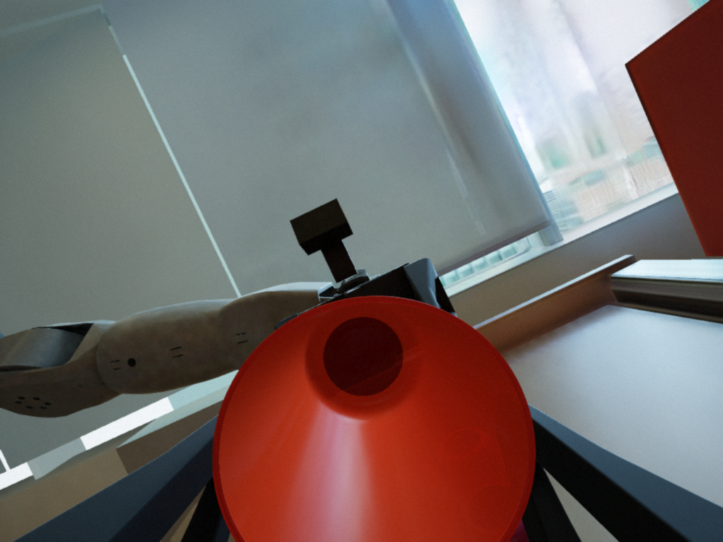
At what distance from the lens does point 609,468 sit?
0.200 feet

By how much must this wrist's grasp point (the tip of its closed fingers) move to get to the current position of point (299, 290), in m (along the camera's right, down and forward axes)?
(-0.071, -0.023, 0.259)

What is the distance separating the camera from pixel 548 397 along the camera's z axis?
47.5 cm

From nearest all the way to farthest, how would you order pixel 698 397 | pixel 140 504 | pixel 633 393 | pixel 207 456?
1. pixel 140 504
2. pixel 207 456
3. pixel 698 397
4. pixel 633 393

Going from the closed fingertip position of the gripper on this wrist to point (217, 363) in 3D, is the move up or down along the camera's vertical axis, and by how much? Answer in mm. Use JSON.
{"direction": "down", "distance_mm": 61}

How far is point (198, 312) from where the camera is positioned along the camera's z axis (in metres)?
0.389

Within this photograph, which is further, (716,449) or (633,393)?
(633,393)

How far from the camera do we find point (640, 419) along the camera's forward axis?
1.205 ft

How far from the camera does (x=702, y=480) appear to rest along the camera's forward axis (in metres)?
0.280

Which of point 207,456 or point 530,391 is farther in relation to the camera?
point 530,391

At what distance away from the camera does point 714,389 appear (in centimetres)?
36.1

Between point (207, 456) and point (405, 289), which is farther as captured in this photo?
point (405, 289)

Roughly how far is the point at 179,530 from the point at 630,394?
29.03 inches

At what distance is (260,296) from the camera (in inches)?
14.33

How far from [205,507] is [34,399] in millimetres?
499

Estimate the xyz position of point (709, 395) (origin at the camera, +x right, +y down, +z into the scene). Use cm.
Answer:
(37.2, 13.3, 35.7)

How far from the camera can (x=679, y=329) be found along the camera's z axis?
1.606 feet

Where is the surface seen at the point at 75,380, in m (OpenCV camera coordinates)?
(-0.335, 0.128, 0.391)

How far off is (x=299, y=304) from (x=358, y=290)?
0.127 m

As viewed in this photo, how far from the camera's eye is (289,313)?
0.361 meters

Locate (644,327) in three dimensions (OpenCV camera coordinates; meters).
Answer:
(0.455, 0.090, 0.535)

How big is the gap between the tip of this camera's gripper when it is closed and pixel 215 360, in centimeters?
32.8

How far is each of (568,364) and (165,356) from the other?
574 millimetres

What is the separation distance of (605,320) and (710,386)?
25.6cm

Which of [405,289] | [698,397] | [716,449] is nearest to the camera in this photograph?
[405,289]

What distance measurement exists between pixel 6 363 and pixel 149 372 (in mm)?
176

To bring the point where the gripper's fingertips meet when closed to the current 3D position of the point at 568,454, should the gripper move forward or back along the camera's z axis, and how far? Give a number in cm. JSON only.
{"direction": "back", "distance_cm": 3.6}
